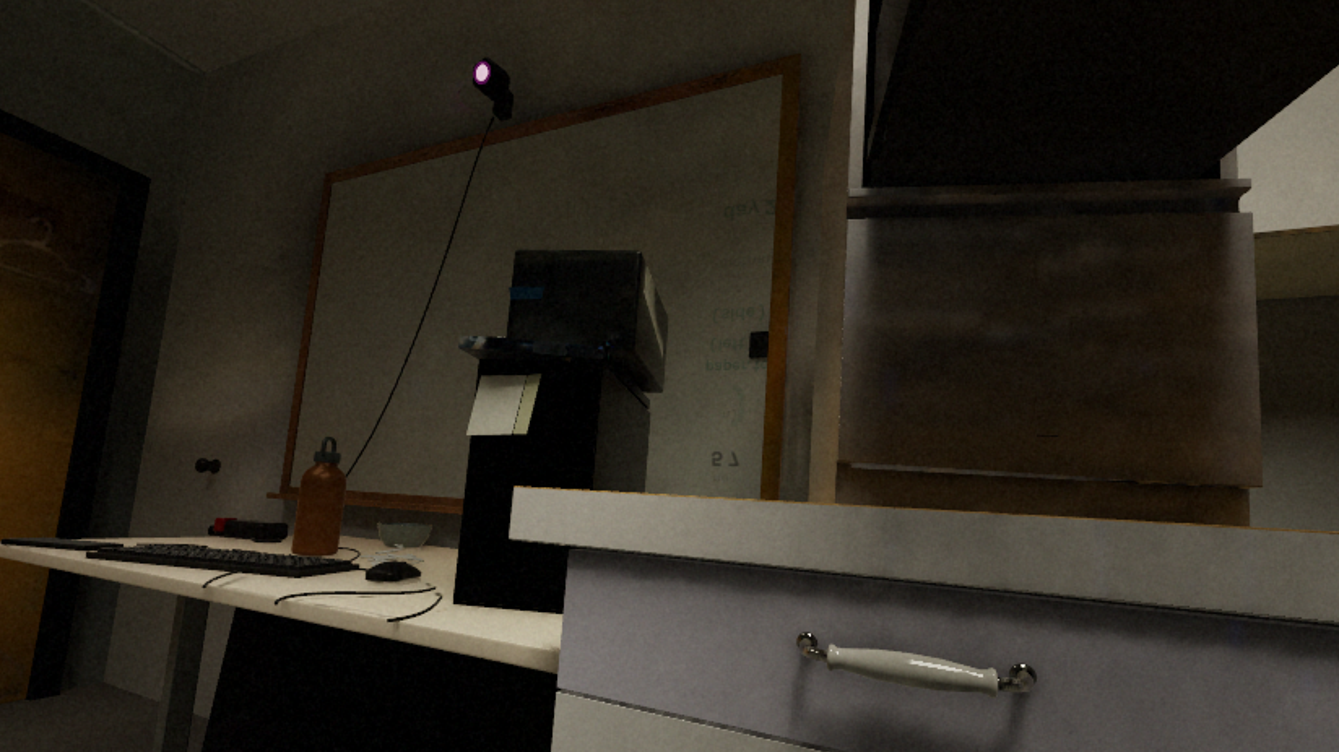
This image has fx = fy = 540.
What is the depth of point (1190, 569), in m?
0.292
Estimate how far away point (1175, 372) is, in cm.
51.3
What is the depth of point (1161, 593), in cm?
29.5
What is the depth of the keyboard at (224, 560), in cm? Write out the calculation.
True size ≈ 46.8 cm
Opposite edges: (97, 549), (351, 571)
Apparent size = √((351 − 97)² + (571 − 549)²) = 255 px
Depth = focal length × true size / apparent size = 540 × 46.8 / 255 = 99.1 cm
